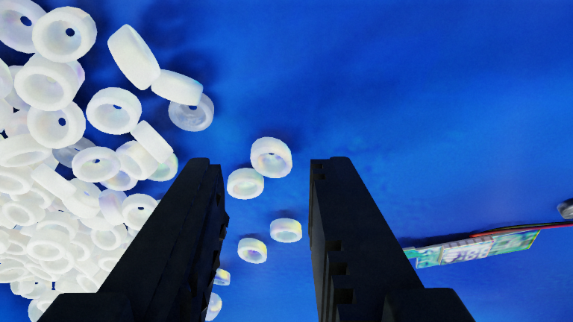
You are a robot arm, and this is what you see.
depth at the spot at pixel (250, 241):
102 millimeters
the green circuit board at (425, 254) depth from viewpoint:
106 millimeters
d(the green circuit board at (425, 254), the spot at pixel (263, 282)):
55 millimeters
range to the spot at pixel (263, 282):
128 millimeters
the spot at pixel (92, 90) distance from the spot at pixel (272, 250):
68 millimeters
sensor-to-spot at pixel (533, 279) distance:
128 millimeters
